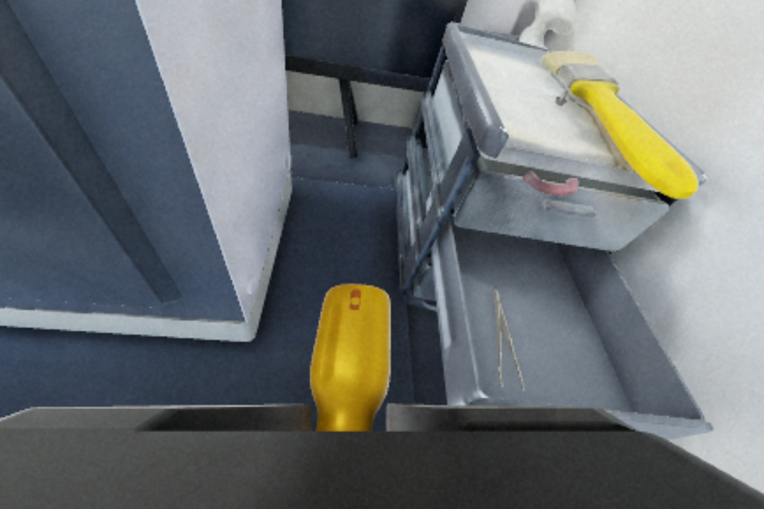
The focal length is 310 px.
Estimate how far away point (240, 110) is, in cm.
15.2
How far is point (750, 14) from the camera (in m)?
0.177
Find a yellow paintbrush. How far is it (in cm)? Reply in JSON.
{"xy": [668, 178], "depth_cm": 14.0}
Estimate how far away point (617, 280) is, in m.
0.207
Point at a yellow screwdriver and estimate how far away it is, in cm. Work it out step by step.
Position in the image: (337, 360)
Endpoints: (312, 357), (390, 357)
Apparent span = 390 − 312 = 78 px
Real span ≈ 2.6 cm
Distance from the camera = focal length × real span / apparent span = 310 × 2.6 / 78 = 10.3 cm
